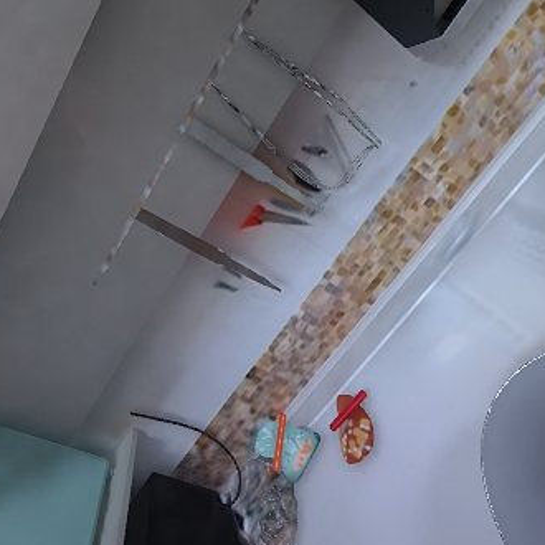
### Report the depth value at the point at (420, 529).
Around 571 mm

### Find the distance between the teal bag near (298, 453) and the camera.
Around 766 mm

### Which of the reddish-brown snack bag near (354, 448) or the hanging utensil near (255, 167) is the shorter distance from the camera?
The hanging utensil

